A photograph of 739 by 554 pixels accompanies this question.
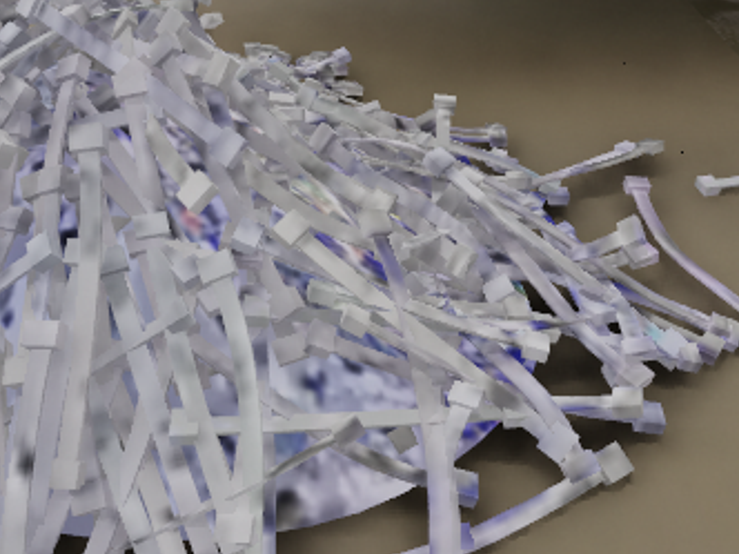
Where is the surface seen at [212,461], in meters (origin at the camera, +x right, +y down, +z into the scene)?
(-0.028, 0.034, 0.141)

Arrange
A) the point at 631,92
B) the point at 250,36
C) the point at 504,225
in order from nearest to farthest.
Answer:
1. the point at 504,225
2. the point at 631,92
3. the point at 250,36

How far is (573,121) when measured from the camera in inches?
10.77

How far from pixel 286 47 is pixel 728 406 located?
25.7 cm

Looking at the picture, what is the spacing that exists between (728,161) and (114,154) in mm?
186

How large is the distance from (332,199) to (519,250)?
47mm

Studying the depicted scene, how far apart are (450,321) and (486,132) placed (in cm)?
12.0

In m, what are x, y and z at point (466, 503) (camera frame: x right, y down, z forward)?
(0.019, 0.044, 0.145)

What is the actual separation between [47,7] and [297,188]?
0.07 m

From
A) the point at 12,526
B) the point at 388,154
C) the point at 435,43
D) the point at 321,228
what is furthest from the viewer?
the point at 435,43

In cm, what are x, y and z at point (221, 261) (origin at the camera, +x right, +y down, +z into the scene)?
(-2.9, -0.3, 15.3)

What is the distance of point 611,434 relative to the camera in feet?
0.52

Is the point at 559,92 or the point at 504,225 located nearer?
the point at 504,225

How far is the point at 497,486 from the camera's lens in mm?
151

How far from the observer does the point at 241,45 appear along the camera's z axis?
35.8cm

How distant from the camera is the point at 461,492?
144 millimetres

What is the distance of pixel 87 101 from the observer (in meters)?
0.18

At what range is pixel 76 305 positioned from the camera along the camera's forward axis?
0.15 meters

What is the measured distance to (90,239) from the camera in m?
0.15

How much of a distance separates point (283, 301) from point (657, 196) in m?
0.13

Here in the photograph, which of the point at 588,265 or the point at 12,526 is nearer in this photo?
the point at 12,526

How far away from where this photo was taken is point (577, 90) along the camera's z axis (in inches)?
11.55

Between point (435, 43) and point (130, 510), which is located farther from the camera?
point (435, 43)
